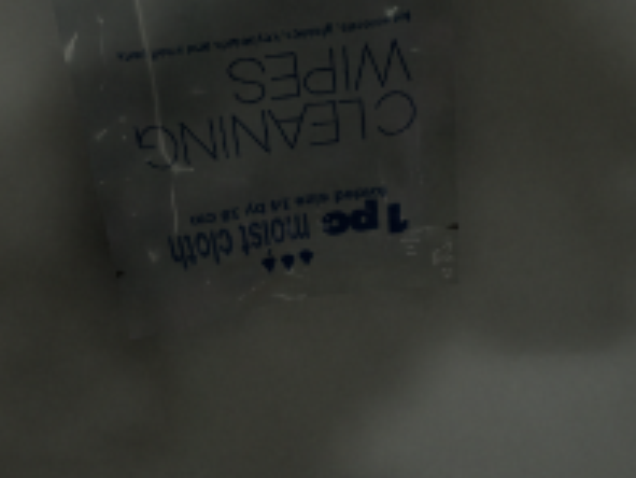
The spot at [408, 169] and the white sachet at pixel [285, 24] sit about 33 mm from each other.
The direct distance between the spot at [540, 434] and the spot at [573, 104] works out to 75 mm.
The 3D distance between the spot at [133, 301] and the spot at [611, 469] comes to 107 mm.
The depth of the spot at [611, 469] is 226 mm.
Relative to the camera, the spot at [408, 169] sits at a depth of 177 mm.
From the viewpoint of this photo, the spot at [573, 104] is 174 mm away.
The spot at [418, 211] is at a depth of 183 mm.
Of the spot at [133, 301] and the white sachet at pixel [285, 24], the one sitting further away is the spot at [133, 301].
